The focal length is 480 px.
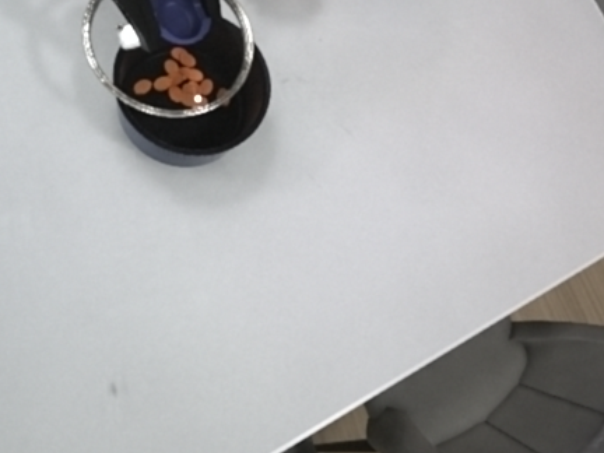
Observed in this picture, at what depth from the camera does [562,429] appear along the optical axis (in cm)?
92.1

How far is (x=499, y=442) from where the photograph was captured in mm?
941

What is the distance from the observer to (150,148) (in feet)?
1.620

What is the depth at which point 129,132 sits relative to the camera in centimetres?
49.5

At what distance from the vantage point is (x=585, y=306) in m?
1.761

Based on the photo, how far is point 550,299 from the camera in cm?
171.2

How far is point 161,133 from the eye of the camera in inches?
21.21

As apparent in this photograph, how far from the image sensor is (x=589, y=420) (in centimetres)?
91.1

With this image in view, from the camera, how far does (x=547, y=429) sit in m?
0.933
